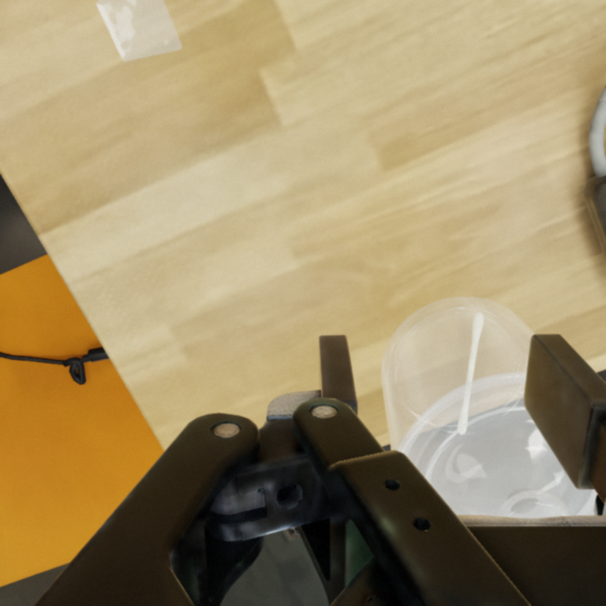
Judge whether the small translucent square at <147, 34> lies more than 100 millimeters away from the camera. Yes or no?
Yes.
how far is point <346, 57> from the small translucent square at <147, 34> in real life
Best guess: 87 millimeters.
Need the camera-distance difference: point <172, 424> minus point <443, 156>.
My estimate is 54 millimeters.
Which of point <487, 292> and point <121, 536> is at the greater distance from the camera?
point <487, 292>
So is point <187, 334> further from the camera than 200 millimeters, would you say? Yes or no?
Yes.
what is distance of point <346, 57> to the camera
276 millimeters, roughly.
